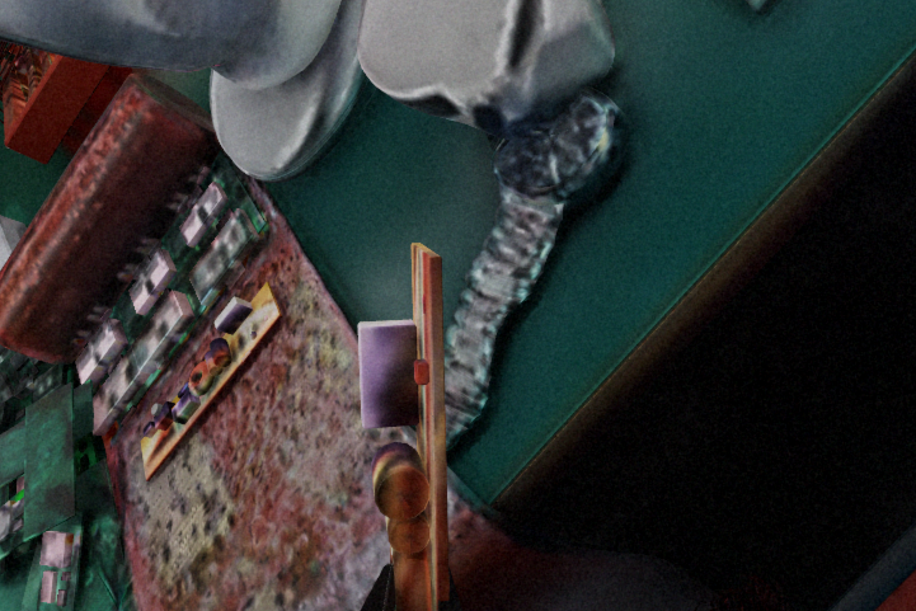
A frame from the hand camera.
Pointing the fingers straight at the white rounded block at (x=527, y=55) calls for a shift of 2.5 cm right and 5.2 cm up.
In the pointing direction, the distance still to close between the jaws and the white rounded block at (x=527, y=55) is 15.3 cm.
